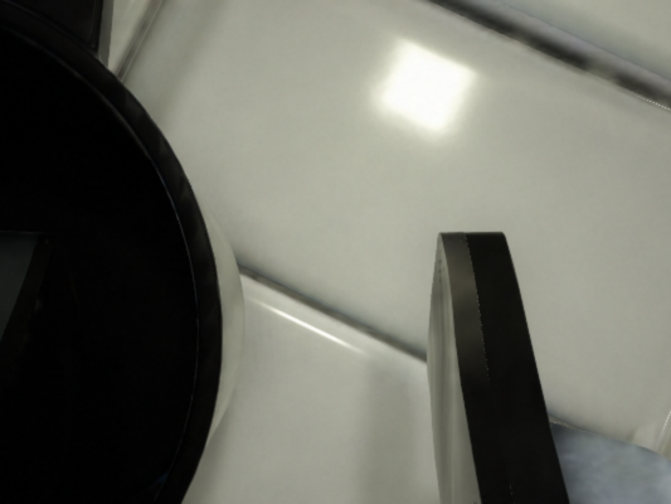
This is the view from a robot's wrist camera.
Operator: The surface at <560, 169> or the surface at <500, 489>: which one is nearer the camera?
Robot: The surface at <500, 489> is closest.
Operator: Quick one: depth of the surface at <251, 418>?
Robot: The surface at <251, 418> sits about 161 millimetres away.
Operator: In this image, which is closer: the surface at <195, 347> or the surface at <209, 374>?
Robot: The nearer one is the surface at <209, 374>.
Operator: i need the depth for the surface at <382, 323>
Robot: I'd say 162 millimetres.
